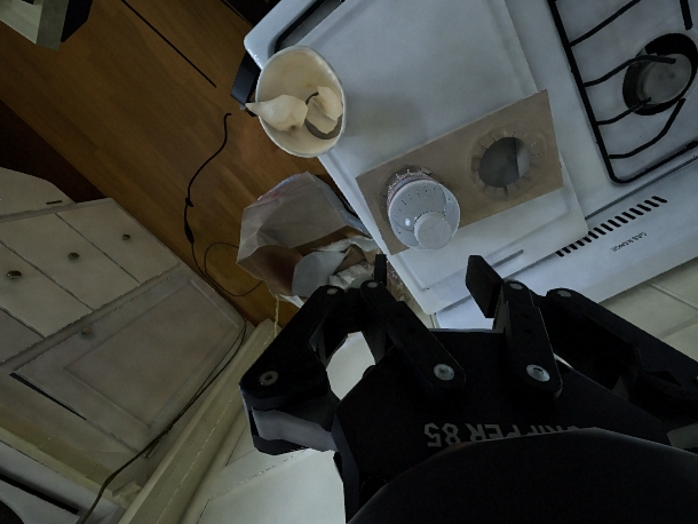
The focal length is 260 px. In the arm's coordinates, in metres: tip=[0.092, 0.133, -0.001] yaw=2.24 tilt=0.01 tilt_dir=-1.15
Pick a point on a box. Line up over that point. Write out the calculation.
Box: pixel (486, 172)
Spot straight below the gripper: (415, 239)
Offset right in the picture ≈ 0.119 m
Offset up in the picture ≈ 0.038 m
Picture right, in the arm's axes = (cos(yaw), sin(yaw)) = (cos(2.24), sin(2.24)) = (-0.620, 0.784)
Picture up, in the arm's axes = (-sin(yaw), cos(yaw)) = (-0.784, -0.620)
Move = offset right × picture right + offset up × picture up = 0.119 × (-0.620, 0.784) + 0.038 × (-0.784, -0.620) = (-0.104, 0.070) m
New position = tip + move = (0.092, 0.133) + (-0.104, 0.070) = (-0.012, 0.203) m
Distance to move = √((-0.104)² + 0.070²) = 0.125 m
Lined up already (within 0.02 m)? 0.125 ≥ 0.02, so no
